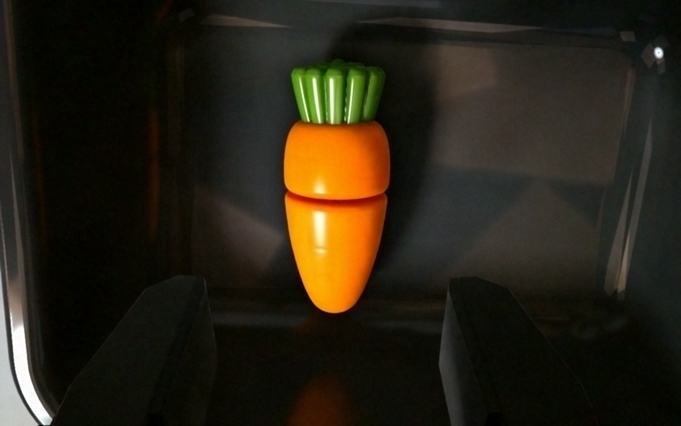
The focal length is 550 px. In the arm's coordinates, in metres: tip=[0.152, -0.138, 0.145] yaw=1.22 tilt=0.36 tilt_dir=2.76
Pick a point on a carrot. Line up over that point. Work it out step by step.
Carrot: at (331, 106)
Where the gripper would land: (329, 231)
Offset right in the image ≈ 0.000 m
Offset up in the image ≈ 0.040 m
Image right, in the arm's axes = (cos(yaw), sin(yaw)) = (cos(1.22), sin(1.22)) = (0.344, 0.939)
Image up, in the arm's axes = (-sin(yaw), cos(yaw)) = (-0.939, 0.344)
Move = offset right × image right + offset up × image up = 0.000 × (0.344, 0.939) + 0.040 × (-0.939, 0.344) = (-0.038, 0.014) m
Goal = tip + move = (0.152, -0.138) + (-0.038, 0.014) = (0.114, -0.124) m
Distance to move = √((-0.038)² + 0.014²) = 0.040 m
Already lined up (within 0.02 m)? 0.040 ≥ 0.02, so no
